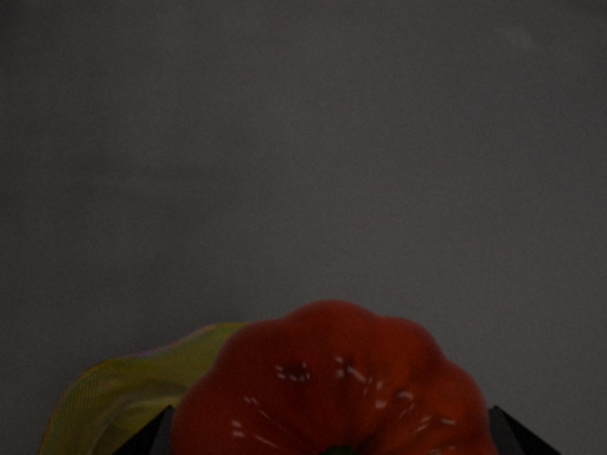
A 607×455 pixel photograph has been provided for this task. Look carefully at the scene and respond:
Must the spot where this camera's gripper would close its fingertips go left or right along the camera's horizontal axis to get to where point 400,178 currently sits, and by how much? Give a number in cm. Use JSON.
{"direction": "right", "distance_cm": 5.1}

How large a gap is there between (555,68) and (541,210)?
0.101 m

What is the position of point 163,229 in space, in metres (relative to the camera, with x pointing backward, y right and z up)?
(-0.346, -0.083, -0.001)

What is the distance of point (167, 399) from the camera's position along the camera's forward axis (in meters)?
0.279

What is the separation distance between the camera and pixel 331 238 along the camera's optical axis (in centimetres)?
34.3

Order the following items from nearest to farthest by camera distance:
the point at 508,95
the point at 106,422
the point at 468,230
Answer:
the point at 106,422 < the point at 468,230 < the point at 508,95

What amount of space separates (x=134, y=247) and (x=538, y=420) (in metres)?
0.244

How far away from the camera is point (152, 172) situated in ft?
1.173

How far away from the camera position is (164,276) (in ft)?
1.103

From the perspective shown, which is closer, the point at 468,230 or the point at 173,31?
the point at 468,230

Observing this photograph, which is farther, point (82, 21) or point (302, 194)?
point (82, 21)

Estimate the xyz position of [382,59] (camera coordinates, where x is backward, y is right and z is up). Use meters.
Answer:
(-0.382, 0.052, 0.110)

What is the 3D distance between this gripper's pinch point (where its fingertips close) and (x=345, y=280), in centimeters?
16.5

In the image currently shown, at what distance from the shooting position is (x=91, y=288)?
1.097 feet

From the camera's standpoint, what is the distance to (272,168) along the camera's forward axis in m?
0.358

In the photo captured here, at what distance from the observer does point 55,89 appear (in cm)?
37.7

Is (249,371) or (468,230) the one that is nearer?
(249,371)

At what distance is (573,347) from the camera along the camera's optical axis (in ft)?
1.052

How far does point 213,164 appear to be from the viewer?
359 millimetres

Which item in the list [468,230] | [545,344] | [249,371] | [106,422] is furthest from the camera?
[468,230]

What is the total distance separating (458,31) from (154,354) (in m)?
0.282

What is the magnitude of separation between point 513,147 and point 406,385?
0.267 m

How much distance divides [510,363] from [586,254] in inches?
3.16

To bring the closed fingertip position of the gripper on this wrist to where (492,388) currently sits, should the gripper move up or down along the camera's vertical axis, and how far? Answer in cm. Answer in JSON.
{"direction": "down", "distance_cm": 2.8}

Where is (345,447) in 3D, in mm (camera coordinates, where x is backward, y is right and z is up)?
(-131, 9, -50)

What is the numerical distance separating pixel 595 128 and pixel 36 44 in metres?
0.367

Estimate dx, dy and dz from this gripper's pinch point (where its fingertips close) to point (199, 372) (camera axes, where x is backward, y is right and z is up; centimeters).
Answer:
(-10.2, -5.7, -1.0)
